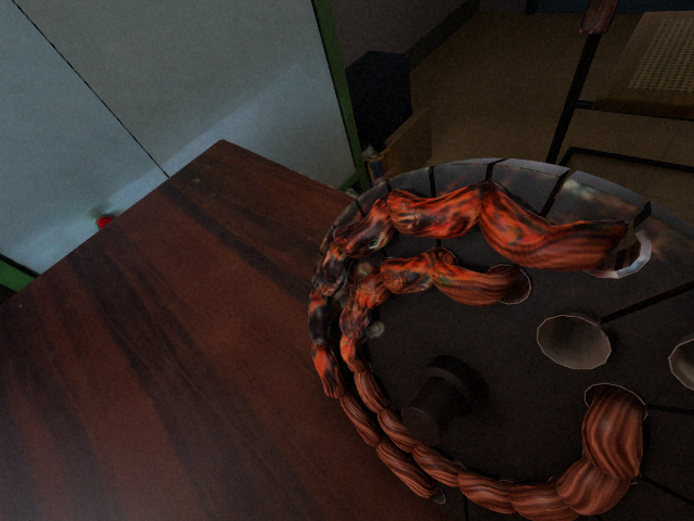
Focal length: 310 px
(1) Estimate how far from the lens point <159, 66> is. Report lengths in meters. A rough figure will do.
Solution: 0.60 meters.
(2) Estimate how far from the lens point <446, 423> is. Report lengths in meters. A rough figure will do.
Solution: 0.08 meters.
(3) Estimate how far from the lens point <401, 231> is. Report lengths in meters. A rough figure will do.
Solution: 0.09 meters.
(4) Estimate how far from the lens point <690, 41> is. Report lengths in meters. A rough figure will do.
Solution: 0.72 meters.
(5) Estimate how far from the lens point <609, 376> is. Report lengths in meters. A rough figure will do.
Solution: 0.07 meters.
(6) Estimate how far from the lens point <363, 295> is. Report lengths in meters. A rough figure will do.
Solution: 0.10 meters.
(7) Is point <373, 179> at less than 0.68 meters from the camera? Write 1 for yes and 0 for no.
Solution: 0
(8) distance from point <446, 423> to point <159, 66>? Report lengths in meters. A rough figure will do.
Solution: 0.77 meters.
